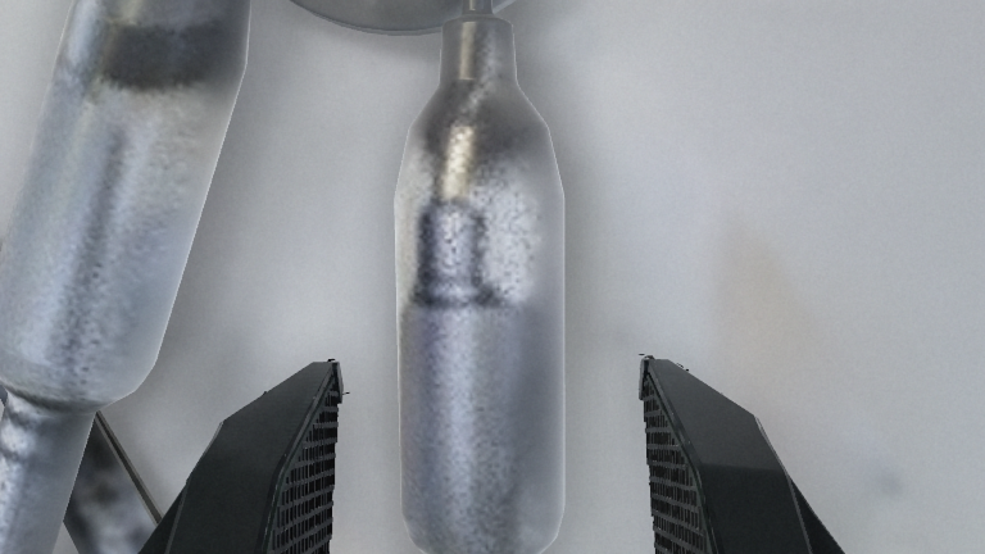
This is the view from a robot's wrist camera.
**Question:** Relative to where the hand is now, is point (x=99, y=207) left or right? Use a full sentence.
**Answer:** In this image, point (x=99, y=207) sits on the gripper's left.

**Question:** left or right to line up w/ point (x=186, y=85)? Use a full sentence.
**Answer:** In this image, point (x=186, y=85) sits on the gripper's left.

**Question:** hey which is nearer the gripper tips, point (x=189, y=60) or the silver screwdriver at pixel (x=494, y=205)? Use a full sentence.
**Answer:** Between point (x=189, y=60) and the silver screwdriver at pixel (x=494, y=205), my fingertips are closest to the silver screwdriver at pixel (x=494, y=205).

**Question:** If I'm looking through this camera, how far away is point (x=99, y=207), in meters? Use a full sentence.
**Answer:** The range from the camera to point (x=99, y=207) is 0.107 m.

